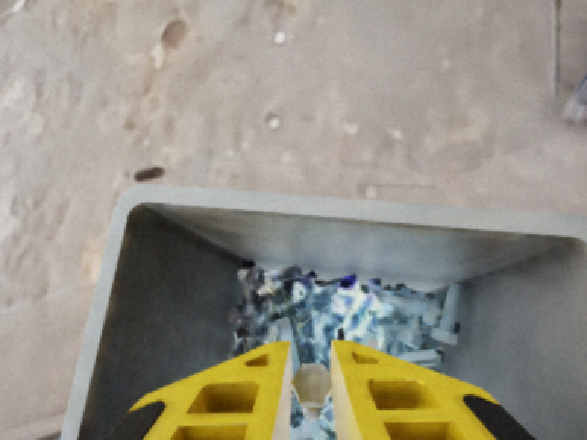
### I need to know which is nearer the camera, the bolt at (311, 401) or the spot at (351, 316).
the bolt at (311, 401)

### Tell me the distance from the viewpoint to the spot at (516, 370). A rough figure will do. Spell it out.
ten centimetres

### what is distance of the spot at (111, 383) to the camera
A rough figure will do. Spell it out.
ten centimetres

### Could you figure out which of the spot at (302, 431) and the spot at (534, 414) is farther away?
the spot at (302, 431)

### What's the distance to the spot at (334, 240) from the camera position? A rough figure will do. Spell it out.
eleven centimetres

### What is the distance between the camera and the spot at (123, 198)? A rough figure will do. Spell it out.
ten centimetres

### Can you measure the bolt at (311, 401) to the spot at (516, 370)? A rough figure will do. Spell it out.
six centimetres

